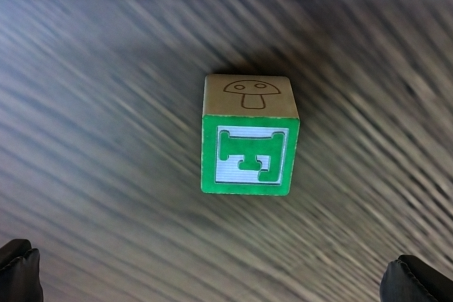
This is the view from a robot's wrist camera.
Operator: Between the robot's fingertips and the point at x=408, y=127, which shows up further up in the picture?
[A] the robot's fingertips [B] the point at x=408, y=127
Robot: B
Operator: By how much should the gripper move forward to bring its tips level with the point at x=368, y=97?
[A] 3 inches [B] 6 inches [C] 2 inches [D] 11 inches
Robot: A
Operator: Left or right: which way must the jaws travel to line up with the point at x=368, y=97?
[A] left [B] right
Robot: B
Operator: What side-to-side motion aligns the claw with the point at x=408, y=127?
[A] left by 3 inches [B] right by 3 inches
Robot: B
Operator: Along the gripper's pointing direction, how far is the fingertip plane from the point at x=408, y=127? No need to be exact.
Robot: 3 inches.
